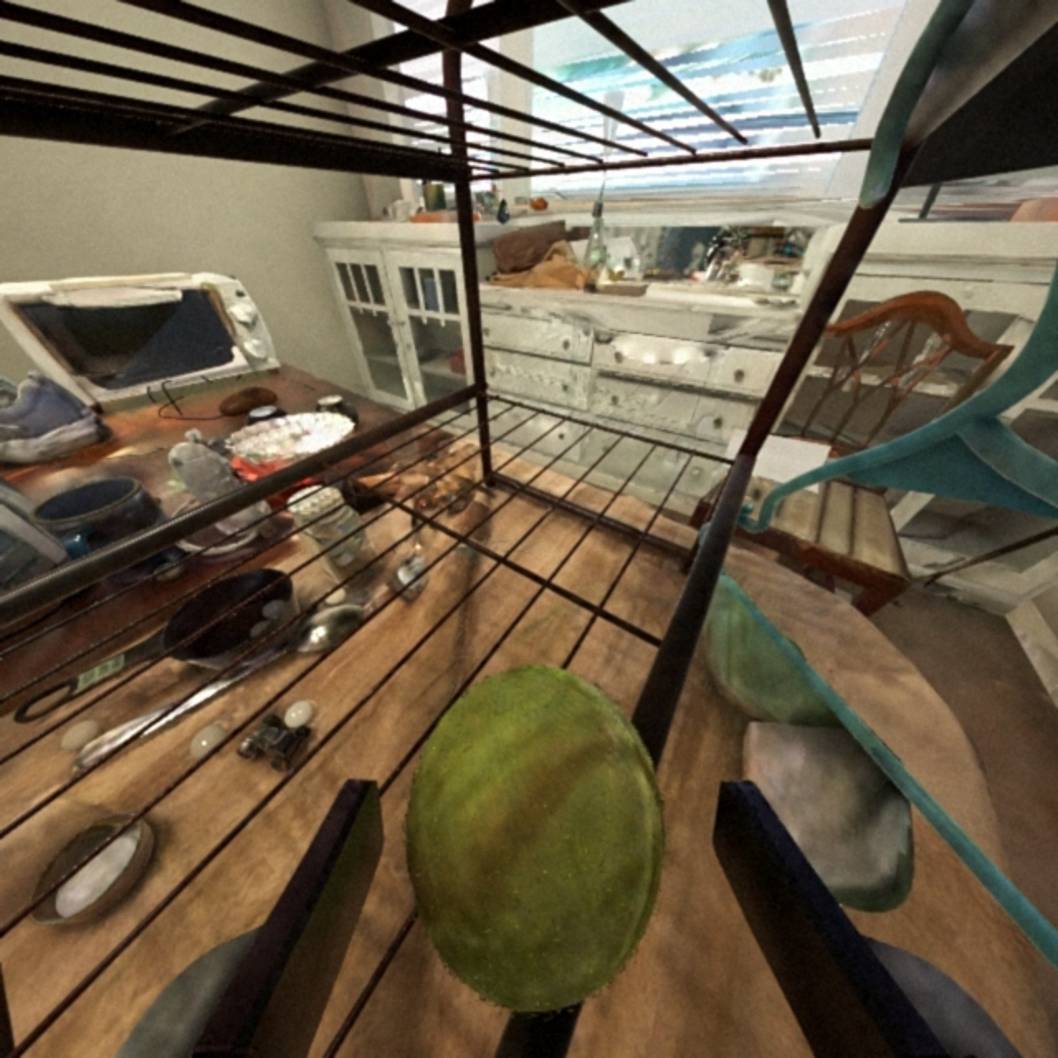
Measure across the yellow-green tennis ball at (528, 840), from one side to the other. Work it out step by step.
True size ~ 5.4 cm
Opposite edges: (406, 840), (664, 840)
Size in the image = 664 - 406 = 258 px
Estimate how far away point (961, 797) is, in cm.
21.8
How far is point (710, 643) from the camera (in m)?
0.267
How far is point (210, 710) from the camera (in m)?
0.257
